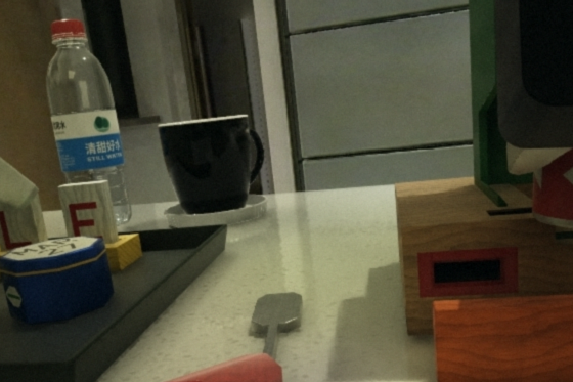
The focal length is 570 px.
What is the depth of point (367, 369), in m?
0.228
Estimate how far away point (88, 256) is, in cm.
31.8
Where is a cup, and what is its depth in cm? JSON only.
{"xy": [218, 171], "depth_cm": 53.9}
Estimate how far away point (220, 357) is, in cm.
25.4
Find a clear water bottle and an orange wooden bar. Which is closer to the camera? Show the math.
Clear water bottle: at (100, 138), depth: about 57.4 cm
Orange wooden bar: at (521, 334), depth: about 19.6 cm
Depths: 19.6 < 57.4
Answer: orange wooden bar
